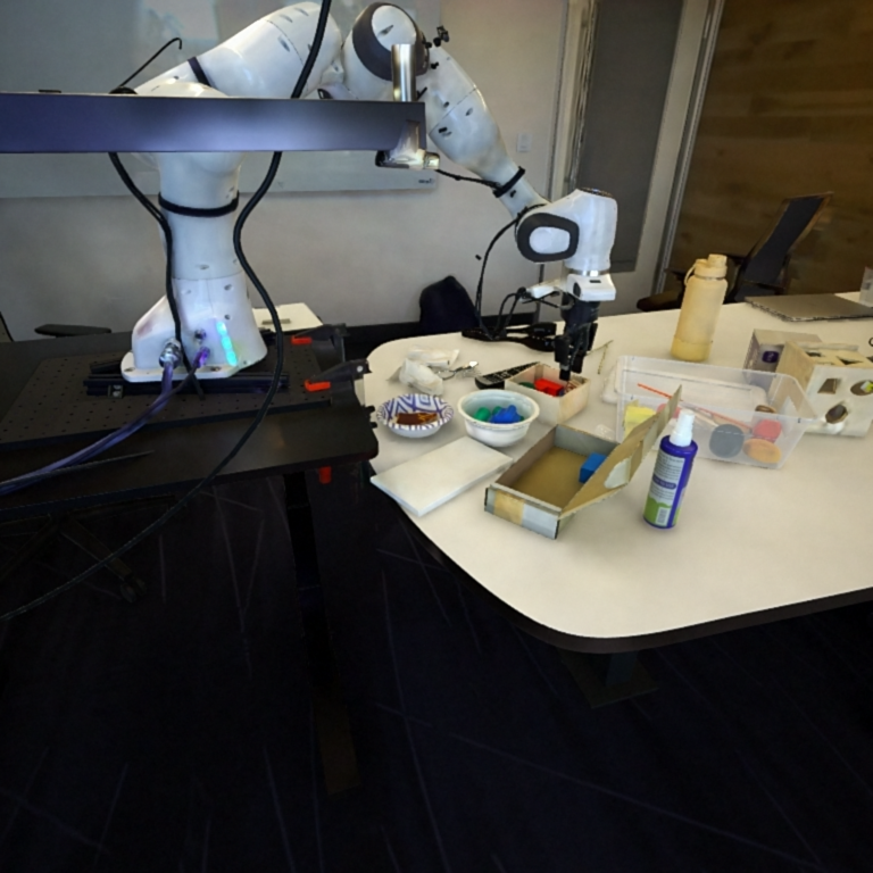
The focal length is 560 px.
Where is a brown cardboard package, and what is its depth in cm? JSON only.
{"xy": [545, 493], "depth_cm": 92.5}
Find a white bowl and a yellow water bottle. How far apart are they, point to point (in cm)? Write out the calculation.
White bowl: at (523, 402), depth ~ 110.8 cm
Yellow water bottle: at (689, 344), depth ~ 142.7 cm
Difference in the image plane ~ 49.9 cm
Depth difference = 142.7 - 110.8 = 31.9 cm
Distance = sqrt(difference in the image plane**2 + depth difference**2) = sqrt(49.9**2 + 31.9**2) = 59.2 cm
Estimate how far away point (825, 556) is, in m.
0.806
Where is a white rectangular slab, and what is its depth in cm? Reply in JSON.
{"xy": [472, 465], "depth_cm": 98.3}
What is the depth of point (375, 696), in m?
1.436
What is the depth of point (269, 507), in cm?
211.7
